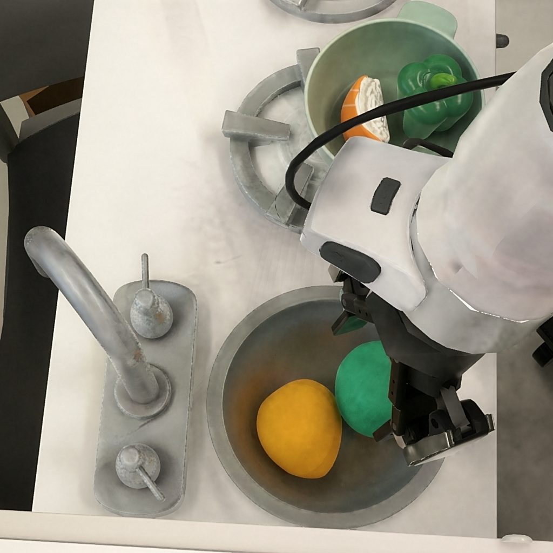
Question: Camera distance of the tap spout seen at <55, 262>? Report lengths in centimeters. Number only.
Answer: 62

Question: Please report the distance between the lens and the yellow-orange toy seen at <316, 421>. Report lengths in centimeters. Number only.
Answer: 75

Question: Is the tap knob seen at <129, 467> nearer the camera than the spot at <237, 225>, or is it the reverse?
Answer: tap knob seen at <129, 467>

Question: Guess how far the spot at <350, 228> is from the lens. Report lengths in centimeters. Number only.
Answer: 55

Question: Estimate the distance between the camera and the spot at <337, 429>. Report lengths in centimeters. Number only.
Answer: 76

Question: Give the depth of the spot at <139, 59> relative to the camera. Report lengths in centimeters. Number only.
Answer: 84

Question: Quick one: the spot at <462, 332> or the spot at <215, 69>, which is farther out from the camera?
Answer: spot at <215, 69>

